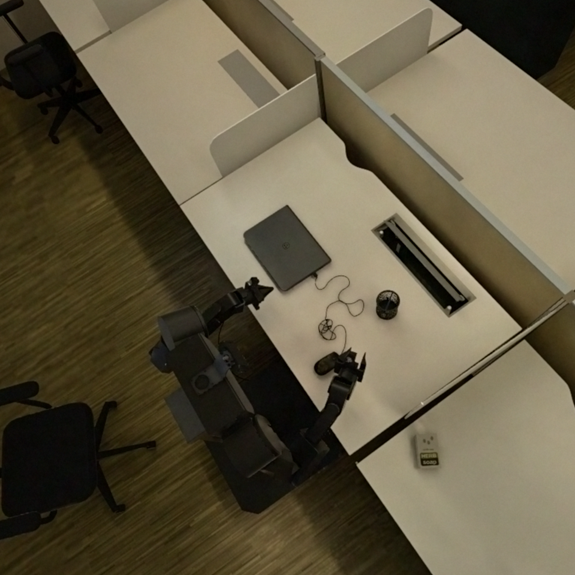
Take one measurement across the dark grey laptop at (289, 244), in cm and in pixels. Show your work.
Physical span ≈ 24.5 cm
Endpoints: (262, 264), (309, 231)
Span in the image = √((309 − 262)² + (264 − 231)²) = 57 px
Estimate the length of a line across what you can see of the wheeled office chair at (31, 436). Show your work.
Physical span ≈ 68.4 cm
Endpoints: (19, 383), (51, 521)
Span in the image = √((51 − 19)² + (521 − 383)²) = 142 px
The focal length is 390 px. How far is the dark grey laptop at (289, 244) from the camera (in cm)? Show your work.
Depth = focal length × physical span / span in the image = 390 × 24.5 / 57 = 167.6 cm
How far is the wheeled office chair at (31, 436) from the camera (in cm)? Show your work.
Depth = focal length × physical span / span in the image = 390 × 68.4 / 142 = 187.9 cm
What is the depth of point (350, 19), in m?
2.103
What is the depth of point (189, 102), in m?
2.058
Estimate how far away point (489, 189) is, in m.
1.687
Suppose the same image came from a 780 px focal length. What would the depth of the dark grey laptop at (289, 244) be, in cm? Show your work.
Depth = focal length × physical span / span in the image = 780 × 24.5 / 57 = 335.3 cm
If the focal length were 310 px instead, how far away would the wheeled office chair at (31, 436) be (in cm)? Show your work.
Depth = focal length × physical span / span in the image = 310 × 68.4 / 142 = 149.3 cm
